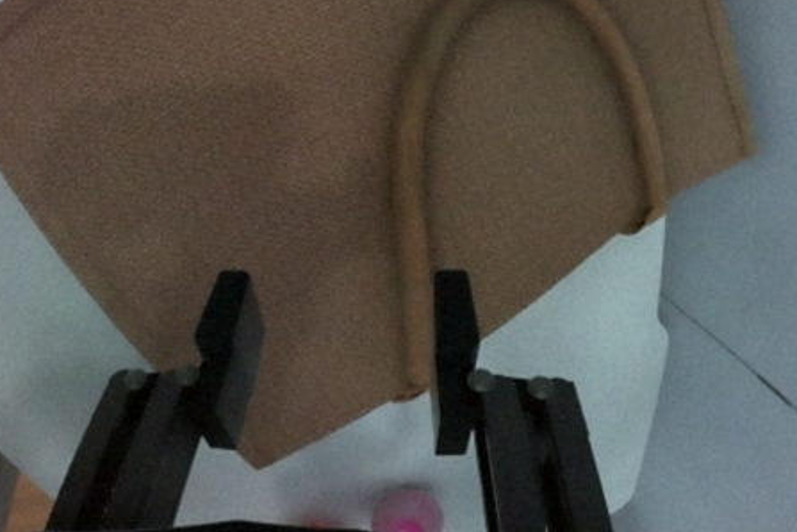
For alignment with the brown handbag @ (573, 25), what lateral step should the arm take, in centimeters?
That's 9.8 cm to the right.
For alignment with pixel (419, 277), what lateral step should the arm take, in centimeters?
That's 2.0 cm to the right.
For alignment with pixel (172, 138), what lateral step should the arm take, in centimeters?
That's 8.2 cm to the left.
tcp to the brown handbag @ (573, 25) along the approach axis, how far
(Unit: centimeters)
About 16.8 cm along the axis.
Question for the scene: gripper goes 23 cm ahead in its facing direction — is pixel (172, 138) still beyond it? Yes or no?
No
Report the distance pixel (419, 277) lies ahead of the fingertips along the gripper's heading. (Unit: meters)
Approx. 0.089 m.
